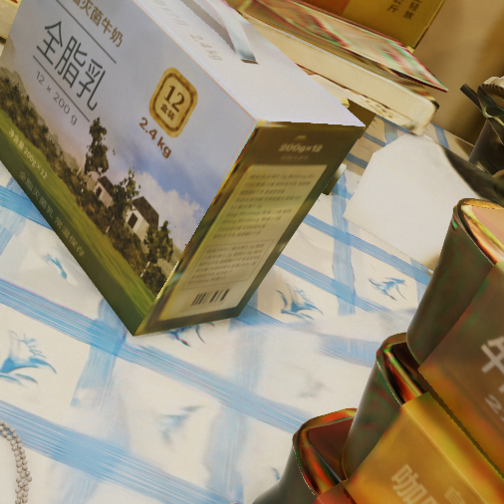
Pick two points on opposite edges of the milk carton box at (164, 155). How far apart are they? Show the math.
Actual span ≈ 30.2 cm
Endpoints: (13, 21), (278, 256)
Span in the image = √((278 − 13)² + (256 − 21)²) = 354 px
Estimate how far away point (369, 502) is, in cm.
49.7
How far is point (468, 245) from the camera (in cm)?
45.1
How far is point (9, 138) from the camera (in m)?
0.759
